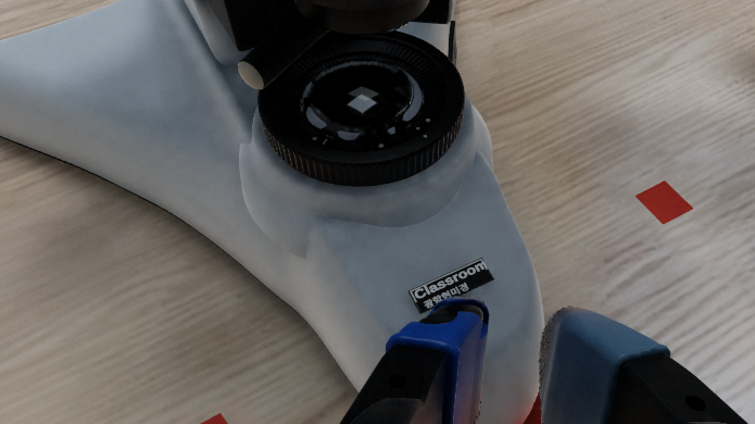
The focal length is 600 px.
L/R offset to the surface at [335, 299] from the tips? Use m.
Left: 0.043 m
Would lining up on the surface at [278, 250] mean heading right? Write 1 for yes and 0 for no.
0
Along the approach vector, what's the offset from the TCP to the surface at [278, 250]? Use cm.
8.6 cm
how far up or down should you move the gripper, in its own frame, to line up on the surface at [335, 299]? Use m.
Down: 0.031 m
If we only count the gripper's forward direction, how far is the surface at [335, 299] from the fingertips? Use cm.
5.7 cm
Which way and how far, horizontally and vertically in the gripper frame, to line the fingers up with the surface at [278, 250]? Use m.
Left: 0.067 m and down: 0.028 m
